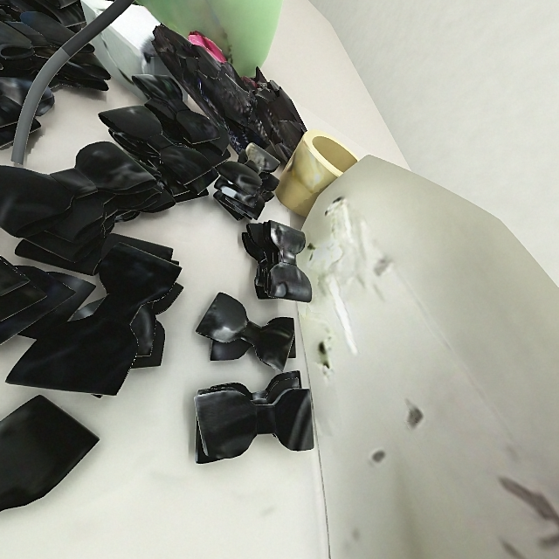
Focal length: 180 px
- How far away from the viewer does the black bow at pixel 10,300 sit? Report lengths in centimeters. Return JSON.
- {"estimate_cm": 6.9}
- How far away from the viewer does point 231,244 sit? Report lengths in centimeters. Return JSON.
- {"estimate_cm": 16.2}
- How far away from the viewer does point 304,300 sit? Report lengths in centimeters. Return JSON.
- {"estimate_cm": 12.7}
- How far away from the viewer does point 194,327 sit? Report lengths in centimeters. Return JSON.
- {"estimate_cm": 12.2}
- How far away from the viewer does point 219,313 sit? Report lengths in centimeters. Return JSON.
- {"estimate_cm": 11.9}
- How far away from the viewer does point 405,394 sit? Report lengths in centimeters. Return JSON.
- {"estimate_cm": 14.6}
